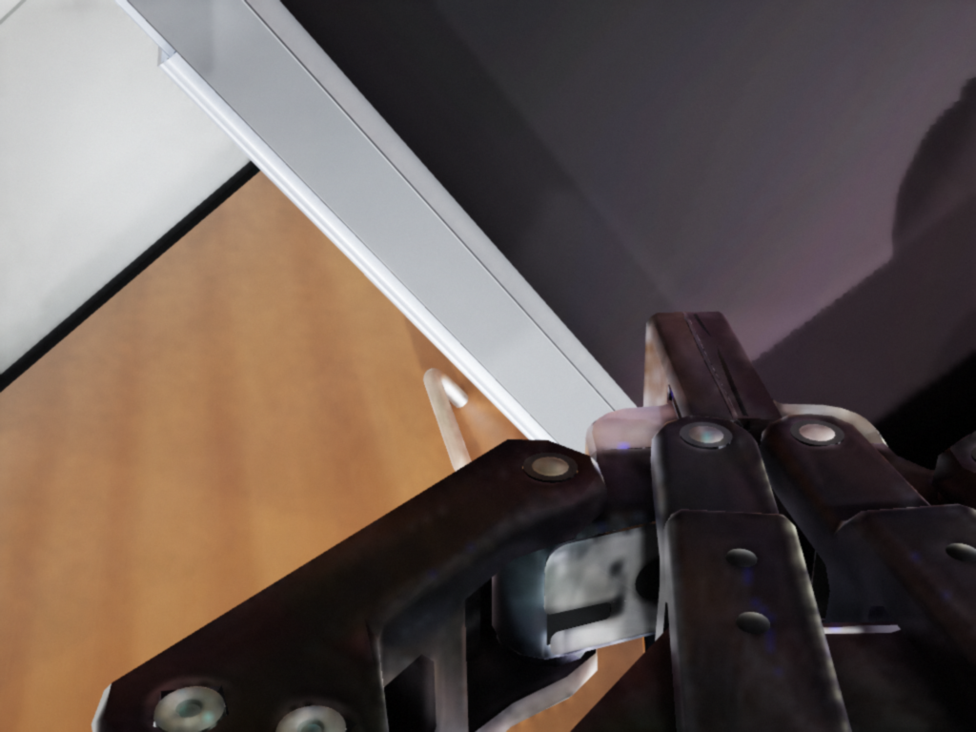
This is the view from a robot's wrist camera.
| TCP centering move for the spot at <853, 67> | Right: 9 centimeters / up: 1 centimeter |
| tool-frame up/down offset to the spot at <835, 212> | Down: 4 centimeters |
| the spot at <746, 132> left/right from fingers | Right: 5 centimeters |
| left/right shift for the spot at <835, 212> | Right: 9 centimeters |
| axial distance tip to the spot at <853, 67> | 19 centimeters |
